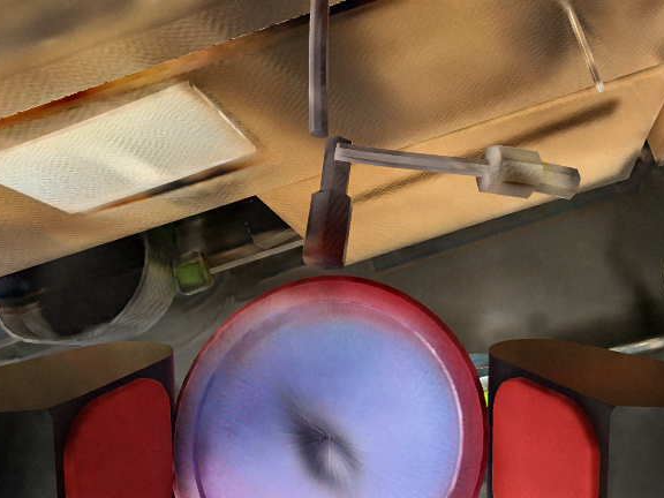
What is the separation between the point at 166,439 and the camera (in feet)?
0.48

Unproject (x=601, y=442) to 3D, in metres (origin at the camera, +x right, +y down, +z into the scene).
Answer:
(0.048, 0.034, 0.115)

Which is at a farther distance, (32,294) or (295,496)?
(32,294)

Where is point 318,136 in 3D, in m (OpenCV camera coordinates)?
(-0.003, -0.030, 0.174)

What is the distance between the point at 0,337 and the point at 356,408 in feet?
2.13

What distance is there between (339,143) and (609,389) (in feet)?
0.28

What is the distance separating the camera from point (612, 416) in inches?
4.43

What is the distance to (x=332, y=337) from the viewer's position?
0.15 m

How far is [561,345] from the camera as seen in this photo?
0.15 m

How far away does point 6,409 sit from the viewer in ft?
0.38

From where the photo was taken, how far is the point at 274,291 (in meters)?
0.15

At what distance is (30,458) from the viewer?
0.12 metres

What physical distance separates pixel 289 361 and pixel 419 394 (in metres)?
0.03

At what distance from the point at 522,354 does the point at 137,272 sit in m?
0.55

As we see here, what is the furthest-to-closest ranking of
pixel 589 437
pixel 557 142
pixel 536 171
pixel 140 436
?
pixel 557 142 > pixel 536 171 > pixel 140 436 > pixel 589 437

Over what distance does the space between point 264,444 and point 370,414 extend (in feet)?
0.08

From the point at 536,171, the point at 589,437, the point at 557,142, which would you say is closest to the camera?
the point at 589,437

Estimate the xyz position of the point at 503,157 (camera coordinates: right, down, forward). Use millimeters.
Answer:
(43, -23, 165)

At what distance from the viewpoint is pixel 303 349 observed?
15.3 cm

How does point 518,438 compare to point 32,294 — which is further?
point 32,294

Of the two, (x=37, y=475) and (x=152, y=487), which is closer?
(x=37, y=475)

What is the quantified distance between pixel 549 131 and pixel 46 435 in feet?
1.49

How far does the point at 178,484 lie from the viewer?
14.8cm
